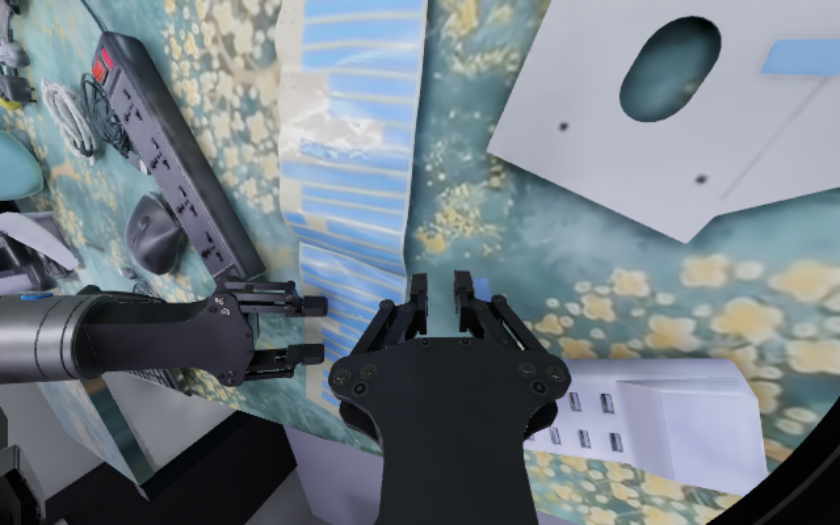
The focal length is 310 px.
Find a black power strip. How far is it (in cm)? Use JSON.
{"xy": [122, 62], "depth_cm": 25.5}
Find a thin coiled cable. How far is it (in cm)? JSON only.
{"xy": [137, 159], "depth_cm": 32.5}
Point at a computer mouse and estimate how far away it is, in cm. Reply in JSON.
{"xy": [156, 244], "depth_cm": 33.5}
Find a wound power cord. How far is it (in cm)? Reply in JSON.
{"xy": [13, 59], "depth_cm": 36.4}
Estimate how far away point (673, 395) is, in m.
0.144
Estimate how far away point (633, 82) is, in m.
0.137
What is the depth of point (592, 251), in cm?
16.6
